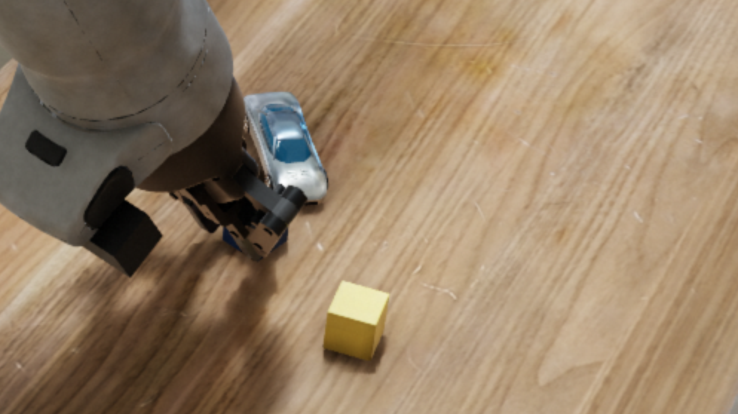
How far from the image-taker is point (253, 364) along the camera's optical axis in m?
1.25

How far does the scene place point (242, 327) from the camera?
1273 mm

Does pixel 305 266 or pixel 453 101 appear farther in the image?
pixel 453 101

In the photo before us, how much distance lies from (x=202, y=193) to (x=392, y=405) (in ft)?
0.48

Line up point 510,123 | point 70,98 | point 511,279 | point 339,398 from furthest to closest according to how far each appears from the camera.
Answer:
point 510,123
point 511,279
point 339,398
point 70,98

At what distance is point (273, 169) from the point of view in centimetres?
135.0

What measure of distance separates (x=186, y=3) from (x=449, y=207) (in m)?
0.32

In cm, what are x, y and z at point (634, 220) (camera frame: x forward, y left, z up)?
(137.3, -14.7, -0.7)

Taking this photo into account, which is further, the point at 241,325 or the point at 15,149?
the point at 241,325

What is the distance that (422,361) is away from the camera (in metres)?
1.27

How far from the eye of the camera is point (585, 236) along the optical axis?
4.455 feet

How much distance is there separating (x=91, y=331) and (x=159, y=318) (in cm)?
3.7

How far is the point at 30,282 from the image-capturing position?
1280 mm

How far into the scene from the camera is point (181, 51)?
1.08m

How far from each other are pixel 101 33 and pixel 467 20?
0.50 metres

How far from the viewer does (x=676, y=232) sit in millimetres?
1369

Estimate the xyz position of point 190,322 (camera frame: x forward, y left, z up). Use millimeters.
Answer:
(1271, 92, -60)
